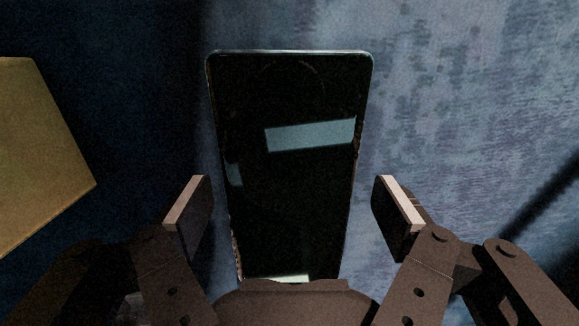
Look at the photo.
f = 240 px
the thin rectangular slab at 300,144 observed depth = 12 cm
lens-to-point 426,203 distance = 16 cm
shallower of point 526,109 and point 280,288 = point 280,288
